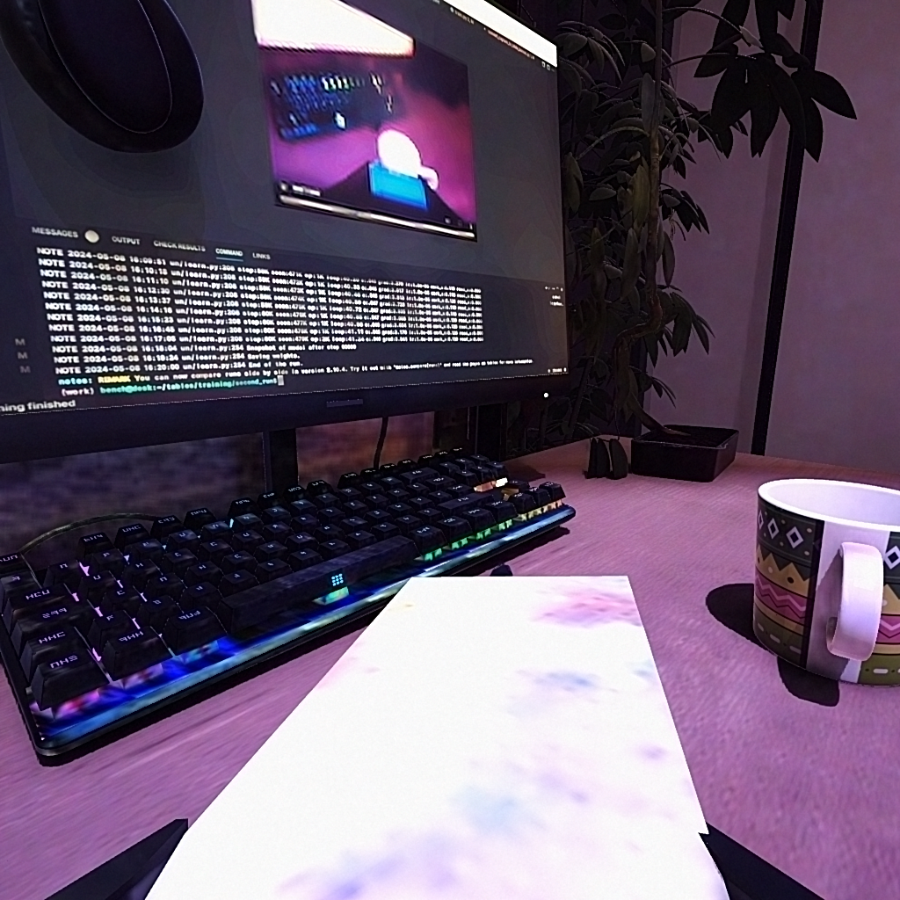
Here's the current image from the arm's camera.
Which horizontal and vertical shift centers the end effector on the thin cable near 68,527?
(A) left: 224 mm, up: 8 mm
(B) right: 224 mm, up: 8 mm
A
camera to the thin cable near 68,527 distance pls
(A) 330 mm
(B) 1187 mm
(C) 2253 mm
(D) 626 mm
A
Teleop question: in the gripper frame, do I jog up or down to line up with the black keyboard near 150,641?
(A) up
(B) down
B
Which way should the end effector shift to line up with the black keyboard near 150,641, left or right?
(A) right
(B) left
B
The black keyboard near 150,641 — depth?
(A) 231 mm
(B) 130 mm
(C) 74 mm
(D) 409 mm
A
